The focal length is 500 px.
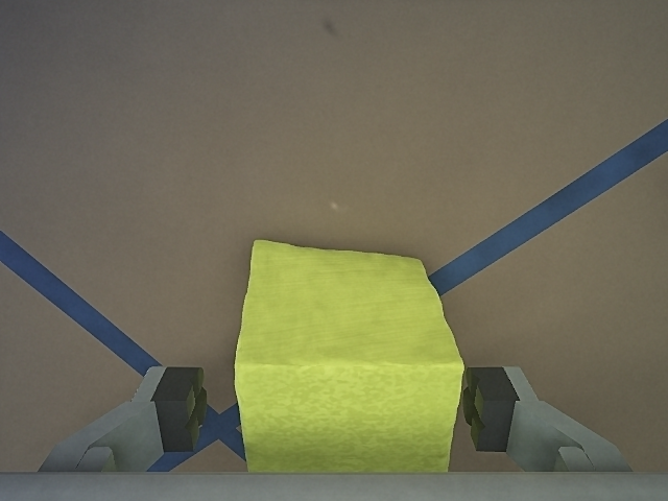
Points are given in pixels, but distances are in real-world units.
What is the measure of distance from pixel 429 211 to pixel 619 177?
6.1 cm

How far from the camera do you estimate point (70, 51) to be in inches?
5.74

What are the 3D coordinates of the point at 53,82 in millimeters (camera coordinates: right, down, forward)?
(-83, -50, 149)

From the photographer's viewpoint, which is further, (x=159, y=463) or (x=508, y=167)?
(x=159, y=463)

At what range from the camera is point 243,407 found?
0.12 m

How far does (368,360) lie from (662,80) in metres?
0.12

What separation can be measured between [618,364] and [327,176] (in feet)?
0.43

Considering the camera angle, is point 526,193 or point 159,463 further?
point 159,463

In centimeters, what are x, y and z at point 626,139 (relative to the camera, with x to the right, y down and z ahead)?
(9.1, -3.4, 15.6)

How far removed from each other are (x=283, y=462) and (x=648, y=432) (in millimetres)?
160

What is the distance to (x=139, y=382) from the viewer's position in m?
0.19

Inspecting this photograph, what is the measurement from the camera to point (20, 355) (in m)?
0.19

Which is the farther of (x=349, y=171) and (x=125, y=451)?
(x=349, y=171)

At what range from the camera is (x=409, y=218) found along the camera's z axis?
0.17m

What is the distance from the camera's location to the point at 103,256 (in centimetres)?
17.2

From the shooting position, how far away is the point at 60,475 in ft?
0.32

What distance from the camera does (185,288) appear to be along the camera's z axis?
177 millimetres

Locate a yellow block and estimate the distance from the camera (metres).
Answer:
[310, 397], 0.120 metres
